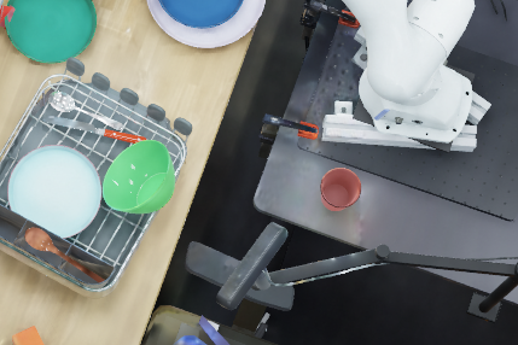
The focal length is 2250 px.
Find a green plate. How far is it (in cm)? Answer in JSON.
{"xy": [44, 27], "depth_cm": 453.5}
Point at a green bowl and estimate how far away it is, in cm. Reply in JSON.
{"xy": [146, 181], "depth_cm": 440.3}
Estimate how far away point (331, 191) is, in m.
4.462
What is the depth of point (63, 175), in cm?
440.2
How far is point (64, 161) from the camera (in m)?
4.402
